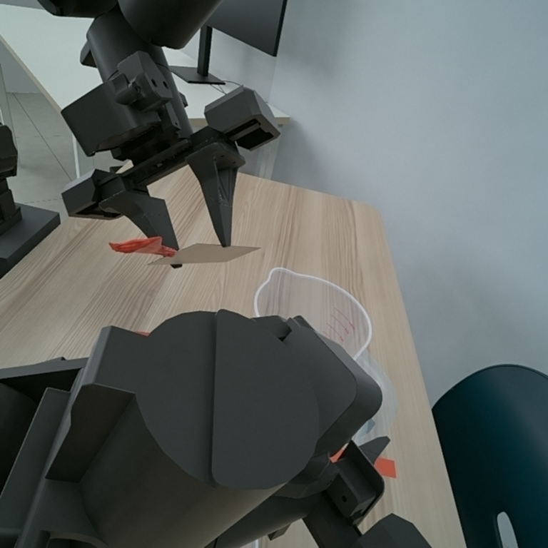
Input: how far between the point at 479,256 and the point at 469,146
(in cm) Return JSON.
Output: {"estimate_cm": 27.0}
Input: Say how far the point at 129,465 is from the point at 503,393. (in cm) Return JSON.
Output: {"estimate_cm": 57.5}
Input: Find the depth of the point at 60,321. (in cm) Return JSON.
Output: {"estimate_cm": 48.5}
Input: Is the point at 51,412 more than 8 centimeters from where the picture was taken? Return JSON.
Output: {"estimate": true}
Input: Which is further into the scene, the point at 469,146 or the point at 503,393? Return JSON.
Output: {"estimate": "point at 469,146"}
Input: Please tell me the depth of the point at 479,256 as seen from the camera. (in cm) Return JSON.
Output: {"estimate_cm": 96.7}
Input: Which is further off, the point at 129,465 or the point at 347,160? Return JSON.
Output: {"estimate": "point at 347,160"}
